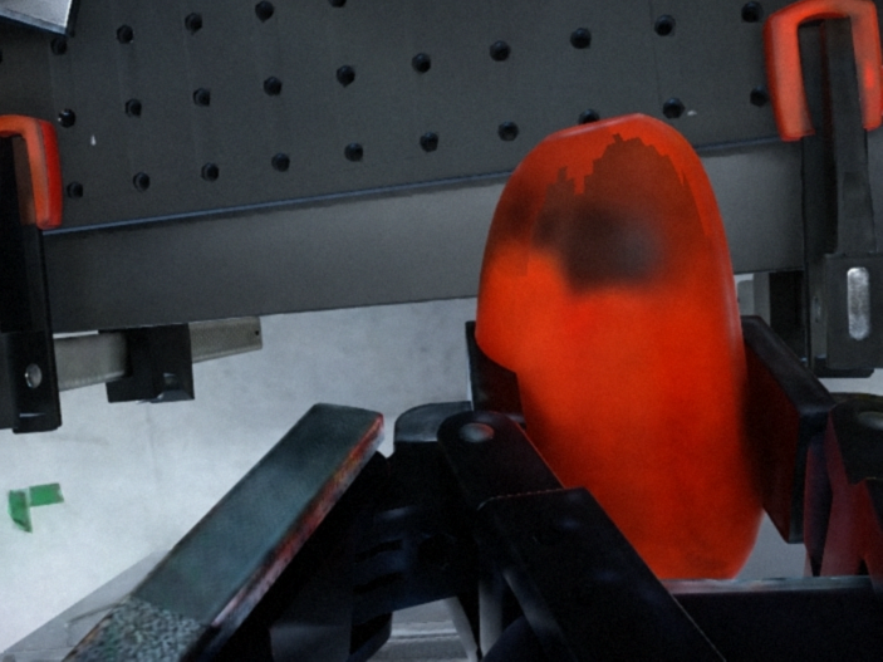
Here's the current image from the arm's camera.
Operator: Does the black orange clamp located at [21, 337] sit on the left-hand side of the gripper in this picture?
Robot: Yes.
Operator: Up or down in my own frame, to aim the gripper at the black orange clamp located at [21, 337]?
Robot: Down.
